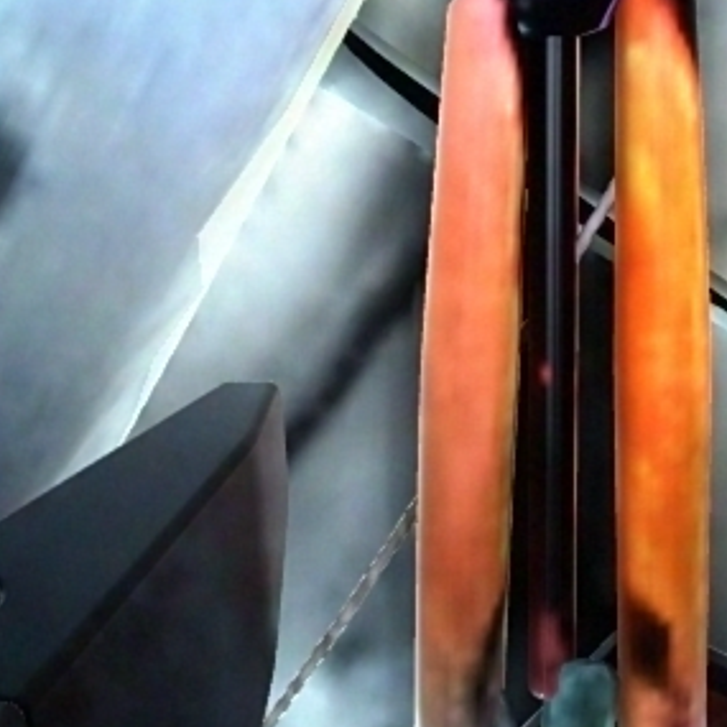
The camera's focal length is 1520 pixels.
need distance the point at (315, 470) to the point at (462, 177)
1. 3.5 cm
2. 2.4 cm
1.
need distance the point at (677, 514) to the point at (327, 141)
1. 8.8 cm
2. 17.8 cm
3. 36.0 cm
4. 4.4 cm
4.
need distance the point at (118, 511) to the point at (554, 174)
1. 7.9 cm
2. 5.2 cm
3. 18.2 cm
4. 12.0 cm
2.
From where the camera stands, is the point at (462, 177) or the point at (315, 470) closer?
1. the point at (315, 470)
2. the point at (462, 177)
2.
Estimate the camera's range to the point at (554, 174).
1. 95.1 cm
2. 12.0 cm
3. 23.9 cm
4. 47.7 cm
2.
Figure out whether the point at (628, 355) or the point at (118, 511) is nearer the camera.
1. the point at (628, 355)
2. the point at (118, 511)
2.
